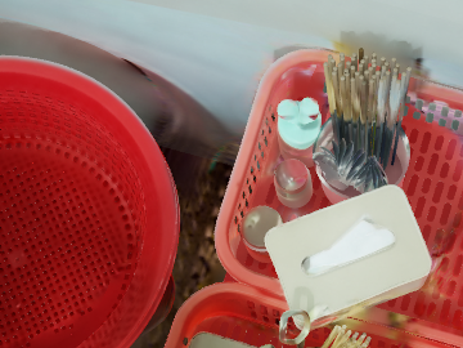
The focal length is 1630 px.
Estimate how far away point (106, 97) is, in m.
2.16
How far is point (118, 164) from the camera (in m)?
2.24
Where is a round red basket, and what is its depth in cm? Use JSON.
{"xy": [103, 342], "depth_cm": 205.4}
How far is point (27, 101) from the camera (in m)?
2.22
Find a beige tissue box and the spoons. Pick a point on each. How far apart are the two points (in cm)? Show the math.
Beige tissue box: pixel (309, 236), depth ≈ 187.2 cm
Spoons: pixel (359, 177), depth ≈ 189.8 cm
Offset in the image plane ≈ 8.9 cm
Depth offset = 189.8 - 187.2 = 2.6 cm
Total distance = √(offset in the image plane² + depth offset²) = √(8.9² + 2.6²) = 9.3 cm
